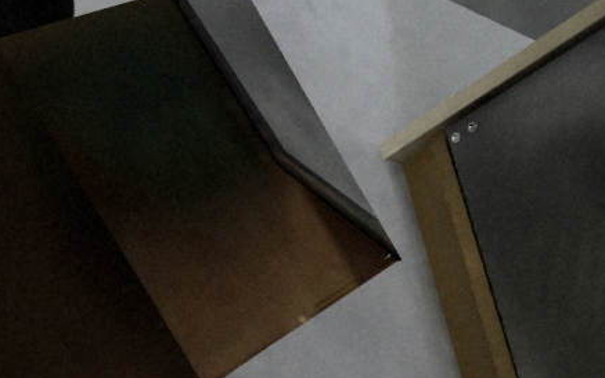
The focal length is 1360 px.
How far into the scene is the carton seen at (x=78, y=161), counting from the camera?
approx. 20.0 inches
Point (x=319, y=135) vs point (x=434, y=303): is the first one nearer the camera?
yes
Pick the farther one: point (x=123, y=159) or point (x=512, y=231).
point (x=512, y=231)
